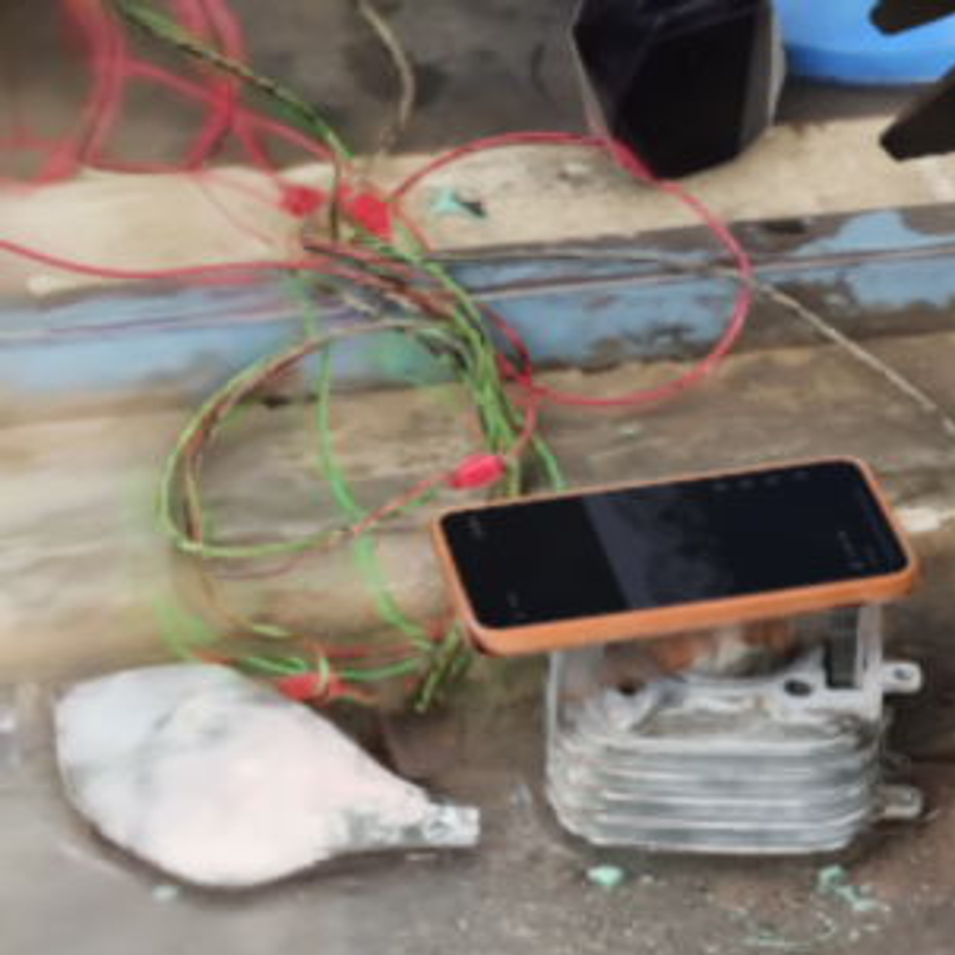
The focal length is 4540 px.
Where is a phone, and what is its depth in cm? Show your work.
Pixel: (839, 539)
Edges: (446, 587), (897, 522)
Span in pixels = sqrt((897 - 446)^2 + (587 - 522)^2) = 456 px
True span ≈ 17.1 cm
Distance = focal length * true span / span in pixels = 4540 * 17.1 / 456 = 170.2 cm
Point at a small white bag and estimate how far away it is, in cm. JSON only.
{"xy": [172, 763], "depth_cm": 168.8}
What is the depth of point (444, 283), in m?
1.807
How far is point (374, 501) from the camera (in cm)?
179.0
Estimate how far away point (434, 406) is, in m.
1.839
